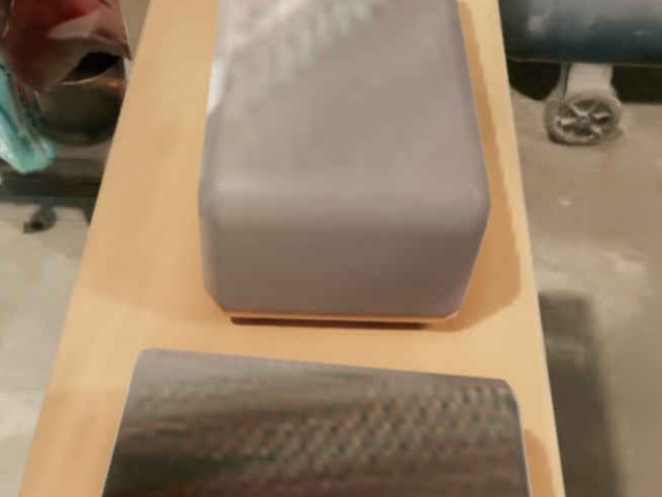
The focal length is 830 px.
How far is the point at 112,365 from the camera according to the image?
21.8 cm

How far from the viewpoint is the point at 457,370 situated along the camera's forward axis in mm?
226

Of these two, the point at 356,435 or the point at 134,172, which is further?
the point at 134,172

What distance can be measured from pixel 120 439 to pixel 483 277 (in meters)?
0.126

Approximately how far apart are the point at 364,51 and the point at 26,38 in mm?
917

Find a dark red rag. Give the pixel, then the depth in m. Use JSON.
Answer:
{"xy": [61, 11], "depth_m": 1.057}

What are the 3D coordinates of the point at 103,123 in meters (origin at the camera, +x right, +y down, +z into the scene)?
(-0.324, -0.178, 1.167)

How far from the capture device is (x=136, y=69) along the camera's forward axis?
0.289 metres

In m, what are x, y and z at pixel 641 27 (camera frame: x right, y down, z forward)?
(0.449, -0.319, 1.252)

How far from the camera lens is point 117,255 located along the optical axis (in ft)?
0.788

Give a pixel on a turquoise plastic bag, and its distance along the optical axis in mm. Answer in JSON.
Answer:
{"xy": [25, 153], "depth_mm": 1041}

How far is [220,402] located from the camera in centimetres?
16.3

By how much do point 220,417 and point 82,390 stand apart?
6.8 cm

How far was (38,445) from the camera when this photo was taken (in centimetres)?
20.3

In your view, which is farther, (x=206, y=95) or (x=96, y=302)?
(x=206, y=95)

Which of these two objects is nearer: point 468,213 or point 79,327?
point 468,213

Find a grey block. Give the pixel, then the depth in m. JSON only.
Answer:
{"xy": [384, 162], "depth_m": 0.199}

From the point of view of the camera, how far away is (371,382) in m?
0.170

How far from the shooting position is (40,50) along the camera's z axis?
1.032m

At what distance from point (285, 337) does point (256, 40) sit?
8.1 cm
